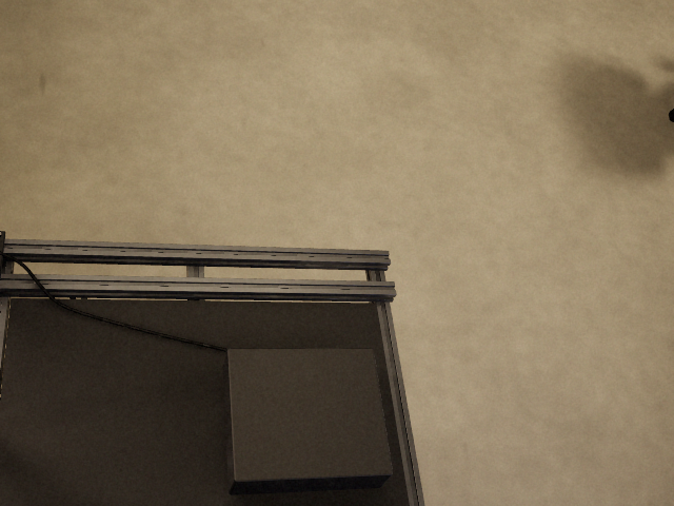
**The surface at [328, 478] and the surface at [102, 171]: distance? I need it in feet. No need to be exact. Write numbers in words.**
five feet

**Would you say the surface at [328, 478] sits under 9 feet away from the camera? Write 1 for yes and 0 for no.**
1

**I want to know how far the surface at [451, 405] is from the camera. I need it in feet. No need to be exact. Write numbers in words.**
eight feet

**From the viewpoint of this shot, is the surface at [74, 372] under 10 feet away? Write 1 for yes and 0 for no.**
1

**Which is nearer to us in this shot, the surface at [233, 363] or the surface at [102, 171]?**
the surface at [233, 363]

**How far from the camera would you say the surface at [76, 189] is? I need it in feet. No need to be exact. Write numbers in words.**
eight feet

